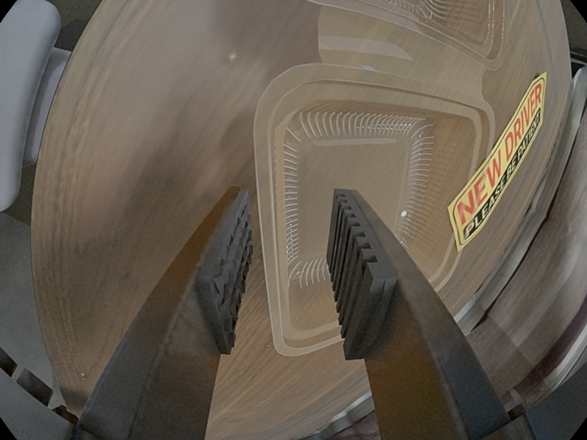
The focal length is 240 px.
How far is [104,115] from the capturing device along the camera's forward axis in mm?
71

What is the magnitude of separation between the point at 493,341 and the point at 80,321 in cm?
62.2

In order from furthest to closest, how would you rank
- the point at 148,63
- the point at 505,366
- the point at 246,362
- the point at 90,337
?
the point at 505,366, the point at 246,362, the point at 90,337, the point at 148,63

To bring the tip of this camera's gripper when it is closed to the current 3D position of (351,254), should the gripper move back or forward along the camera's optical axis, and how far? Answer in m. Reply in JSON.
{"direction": "back", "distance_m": 0.025}

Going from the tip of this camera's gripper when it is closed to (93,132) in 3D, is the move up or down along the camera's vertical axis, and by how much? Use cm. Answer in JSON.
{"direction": "up", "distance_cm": 3.7}

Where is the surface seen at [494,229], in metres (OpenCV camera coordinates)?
(0.309, 0.014, 0.284)

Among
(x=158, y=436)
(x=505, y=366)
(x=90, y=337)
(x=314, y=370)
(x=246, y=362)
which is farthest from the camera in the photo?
(x=505, y=366)

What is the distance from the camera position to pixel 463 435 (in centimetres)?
1.2

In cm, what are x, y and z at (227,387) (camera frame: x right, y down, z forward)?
(-7.1, 18.1, 21.4)

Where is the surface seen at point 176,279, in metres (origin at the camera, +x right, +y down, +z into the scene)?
(-0.017, 0.009, 0.032)

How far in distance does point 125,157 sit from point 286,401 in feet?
1.25

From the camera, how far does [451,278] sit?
0.29 meters

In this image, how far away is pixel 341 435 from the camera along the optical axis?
50.4 centimetres

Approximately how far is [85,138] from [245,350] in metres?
0.19

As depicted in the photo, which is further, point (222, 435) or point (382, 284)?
point (222, 435)

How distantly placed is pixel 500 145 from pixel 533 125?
0.421ft

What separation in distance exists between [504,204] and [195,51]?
1.285 ft

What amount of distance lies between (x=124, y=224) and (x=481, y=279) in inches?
22.16

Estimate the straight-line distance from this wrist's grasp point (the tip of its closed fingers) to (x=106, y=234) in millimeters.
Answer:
94

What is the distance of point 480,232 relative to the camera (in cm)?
25.8

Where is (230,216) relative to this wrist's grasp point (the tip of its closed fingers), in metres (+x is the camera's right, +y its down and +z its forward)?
(-0.014, -0.002, -0.021)

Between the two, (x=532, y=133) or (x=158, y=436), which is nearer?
(x=158, y=436)

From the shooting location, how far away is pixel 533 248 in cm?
30.9

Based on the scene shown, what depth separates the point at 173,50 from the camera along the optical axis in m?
0.07

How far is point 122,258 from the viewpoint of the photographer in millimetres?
104

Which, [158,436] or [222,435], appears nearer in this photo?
[158,436]

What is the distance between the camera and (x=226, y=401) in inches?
9.30
